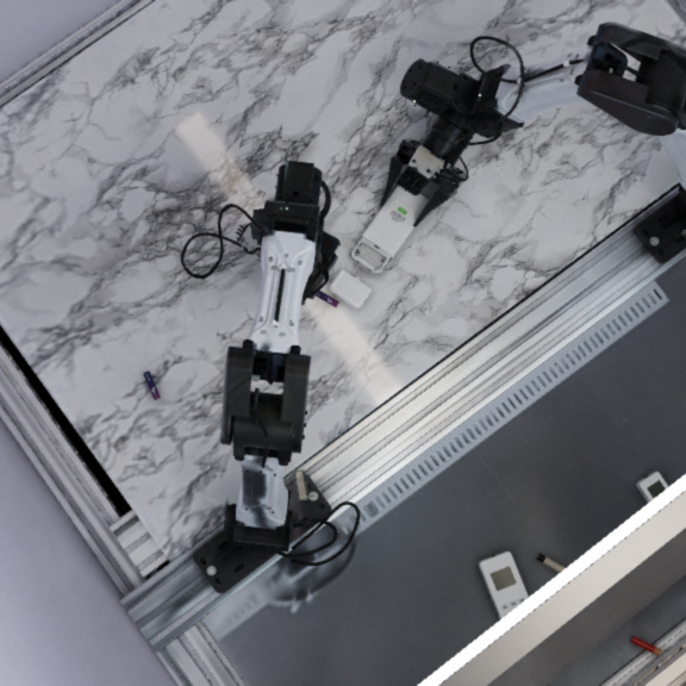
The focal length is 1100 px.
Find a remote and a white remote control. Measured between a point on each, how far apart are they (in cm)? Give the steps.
Remote: at (501, 567), depth ≈ 154.6 cm
White remote control: at (399, 205), depth ≈ 162.3 cm
Offset in the image plane ≈ 53.6 cm
Depth offset = 162.3 - 154.6 = 7.7 cm
Distance = √(offset in the image plane² + depth offset²) = √(53.6² + 7.7²) = 54.2 cm
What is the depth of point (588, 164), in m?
1.649
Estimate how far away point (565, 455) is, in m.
1.586
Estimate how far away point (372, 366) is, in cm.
160.6
